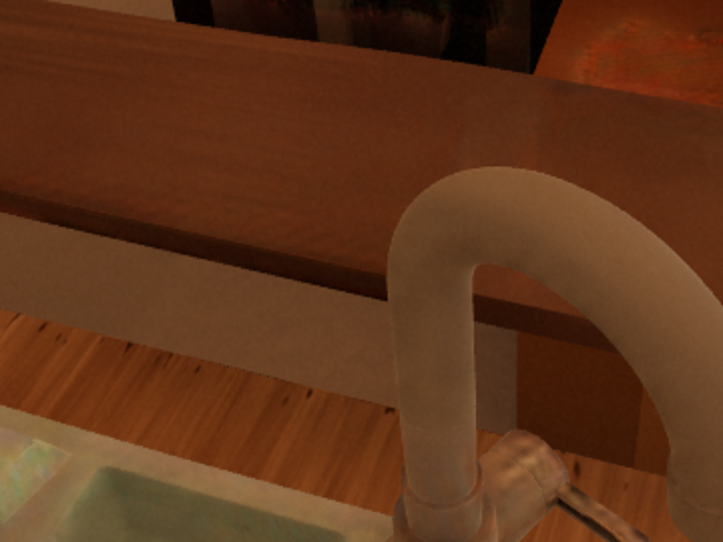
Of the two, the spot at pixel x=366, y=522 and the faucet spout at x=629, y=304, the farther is the spot at pixel x=366, y=522.
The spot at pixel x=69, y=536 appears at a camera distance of thirty-nine centimetres.
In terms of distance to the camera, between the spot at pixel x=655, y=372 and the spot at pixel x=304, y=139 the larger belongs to the spot at pixel x=304, y=139.
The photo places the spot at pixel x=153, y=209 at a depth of fifty centimetres.
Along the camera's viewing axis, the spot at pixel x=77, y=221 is fifty-one centimetres out.
